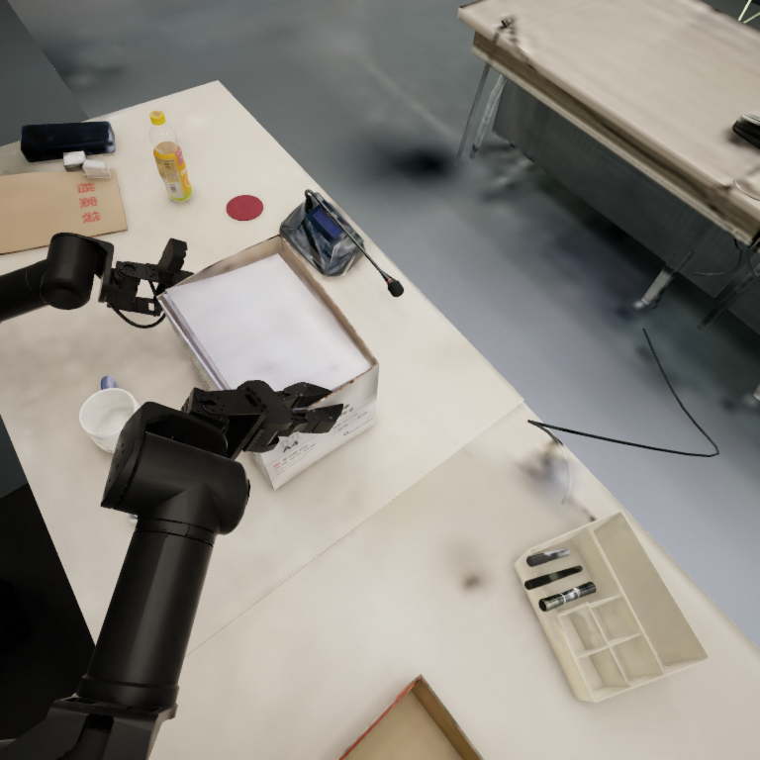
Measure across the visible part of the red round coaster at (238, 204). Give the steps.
Physical size: about 9.1 cm
Edges: (225, 207), (262, 207)
Size in pixels = 262 - 225 = 37 px
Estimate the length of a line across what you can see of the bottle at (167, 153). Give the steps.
Physical size: about 18.3 cm
Edges: (158, 125), (183, 200)
Size in pixels = sqrt((183 - 158)^2 + (200 - 125)^2) = 79 px
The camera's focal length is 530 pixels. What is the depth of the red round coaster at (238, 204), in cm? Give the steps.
Distance = focal length * physical size / size in pixels = 530 * 9.1 / 37 = 130.4 cm
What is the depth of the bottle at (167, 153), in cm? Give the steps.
Distance = focal length * physical size / size in pixels = 530 * 18.3 / 79 = 122.8 cm
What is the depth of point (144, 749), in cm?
38.1
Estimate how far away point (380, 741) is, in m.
0.77
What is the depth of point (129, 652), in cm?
43.4
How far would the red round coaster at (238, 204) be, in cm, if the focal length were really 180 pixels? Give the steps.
Distance = focal length * physical size / size in pixels = 180 * 9.1 / 37 = 44.3 cm
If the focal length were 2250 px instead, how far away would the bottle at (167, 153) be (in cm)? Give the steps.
Distance = focal length * physical size / size in pixels = 2250 * 18.3 / 79 = 521.2 cm
